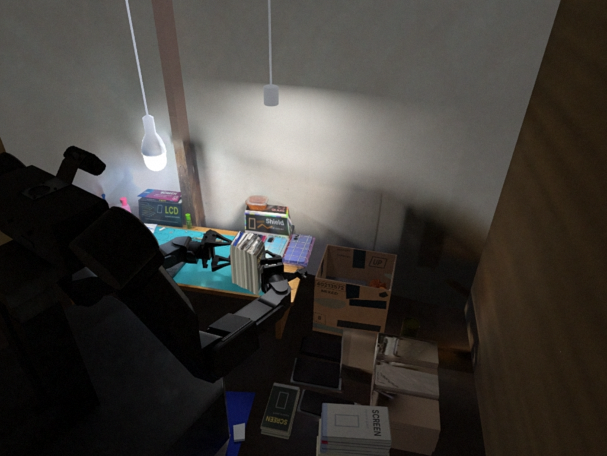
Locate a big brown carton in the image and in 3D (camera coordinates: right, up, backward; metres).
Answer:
(333,300), at (0.105, -0.252, -1.563)

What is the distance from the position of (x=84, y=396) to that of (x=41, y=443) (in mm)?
131

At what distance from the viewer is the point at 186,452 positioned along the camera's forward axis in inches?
43.10

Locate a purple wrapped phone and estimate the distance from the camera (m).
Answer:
(302, 245), 1.657 m

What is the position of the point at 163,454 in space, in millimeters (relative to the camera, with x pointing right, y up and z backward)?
(-319, -515, -1016)

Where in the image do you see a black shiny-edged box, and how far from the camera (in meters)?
(280, 218), 1.678 meters

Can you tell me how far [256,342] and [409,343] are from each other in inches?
21.63

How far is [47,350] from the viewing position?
93.4cm

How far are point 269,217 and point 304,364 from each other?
1.793ft

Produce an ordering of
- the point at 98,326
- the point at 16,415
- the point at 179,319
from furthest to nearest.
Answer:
1. the point at 98,326
2. the point at 16,415
3. the point at 179,319

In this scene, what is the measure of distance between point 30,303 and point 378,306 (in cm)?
103.5

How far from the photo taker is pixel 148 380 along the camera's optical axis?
3.866 ft

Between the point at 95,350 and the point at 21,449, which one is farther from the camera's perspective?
the point at 95,350

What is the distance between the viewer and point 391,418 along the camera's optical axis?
4.050ft

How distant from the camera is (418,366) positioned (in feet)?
4.484

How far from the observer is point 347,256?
1.693 metres

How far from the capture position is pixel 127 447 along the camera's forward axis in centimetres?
102.8

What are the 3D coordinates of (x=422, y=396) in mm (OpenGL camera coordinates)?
(348, -489, -1297)

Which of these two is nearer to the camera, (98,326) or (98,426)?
(98,426)

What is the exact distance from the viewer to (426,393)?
1.289 m
